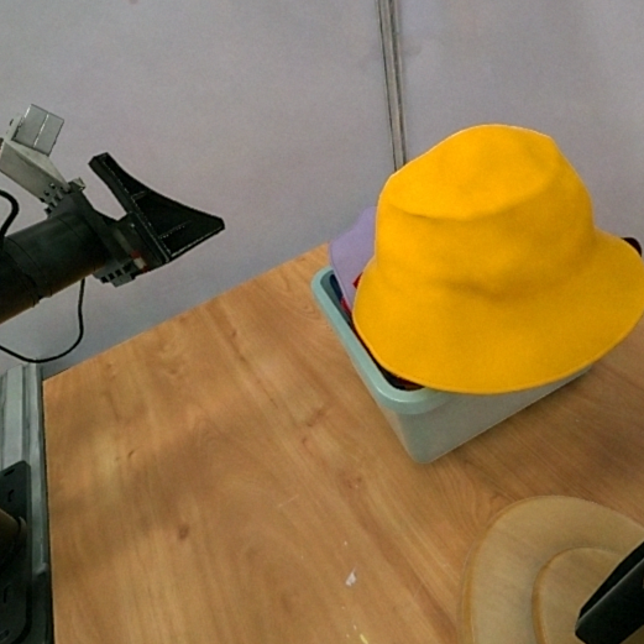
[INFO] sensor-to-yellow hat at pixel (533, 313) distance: 0.308 m
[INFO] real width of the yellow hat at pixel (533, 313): 0.203 m
